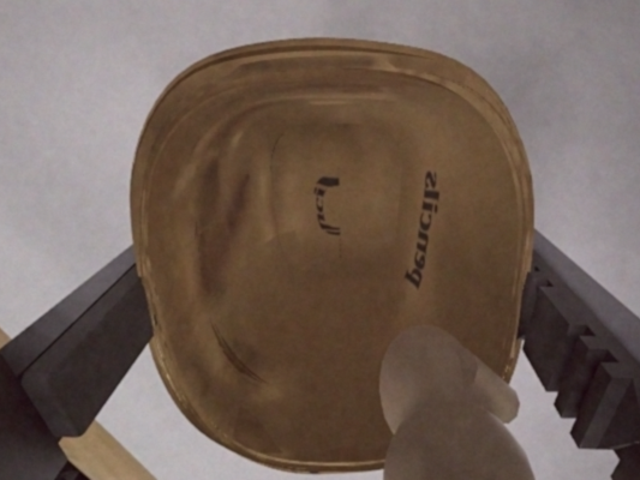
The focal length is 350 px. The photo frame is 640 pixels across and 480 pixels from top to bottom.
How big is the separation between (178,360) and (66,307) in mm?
21

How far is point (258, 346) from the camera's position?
96 millimetres

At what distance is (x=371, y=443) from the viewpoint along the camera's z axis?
2.87 inches

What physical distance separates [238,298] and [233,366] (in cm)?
1.9

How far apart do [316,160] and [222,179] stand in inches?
1.60

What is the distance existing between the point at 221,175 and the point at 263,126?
0.88 inches

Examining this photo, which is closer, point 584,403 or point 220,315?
point 584,403

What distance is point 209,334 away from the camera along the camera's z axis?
0.079 meters

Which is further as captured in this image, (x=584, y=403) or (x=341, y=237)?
(x=341, y=237)

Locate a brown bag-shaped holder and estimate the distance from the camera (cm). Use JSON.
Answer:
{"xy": [382, 162], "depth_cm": 11.7}

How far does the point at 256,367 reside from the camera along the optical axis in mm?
89

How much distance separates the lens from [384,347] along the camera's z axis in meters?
0.096

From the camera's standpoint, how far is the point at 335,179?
0.120 metres

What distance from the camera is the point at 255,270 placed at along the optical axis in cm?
11.1

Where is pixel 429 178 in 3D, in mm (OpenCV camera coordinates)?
(30, -17, 96)

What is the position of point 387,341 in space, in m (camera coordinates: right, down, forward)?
(0.019, 0.028, 0.098)

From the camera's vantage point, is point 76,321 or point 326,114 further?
point 326,114

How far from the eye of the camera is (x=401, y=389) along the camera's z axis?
57 millimetres
